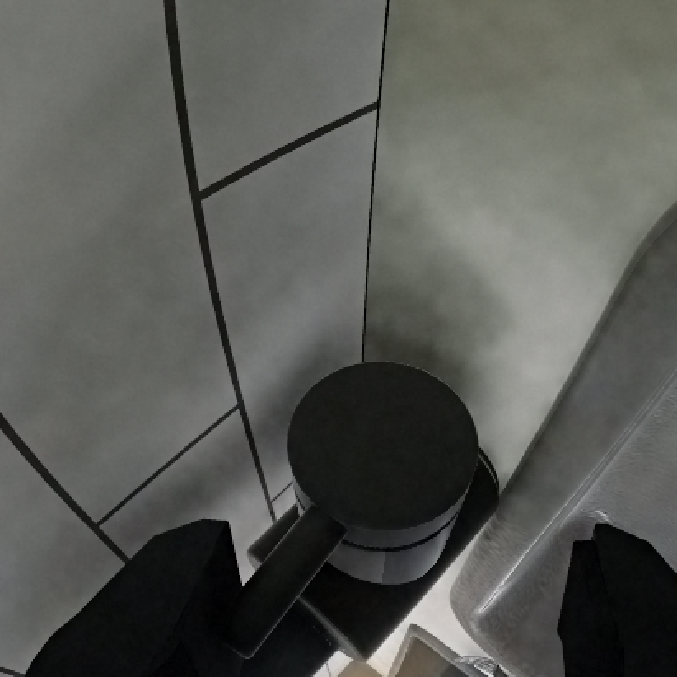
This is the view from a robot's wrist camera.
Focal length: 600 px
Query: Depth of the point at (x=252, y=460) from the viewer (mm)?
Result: It's roughly 133mm from the lens.
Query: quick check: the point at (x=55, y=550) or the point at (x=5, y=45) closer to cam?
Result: The nearer one is the point at (x=5, y=45).
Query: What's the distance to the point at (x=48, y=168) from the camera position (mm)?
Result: Looks like 58mm.
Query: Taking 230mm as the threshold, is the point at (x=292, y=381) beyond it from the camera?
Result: No
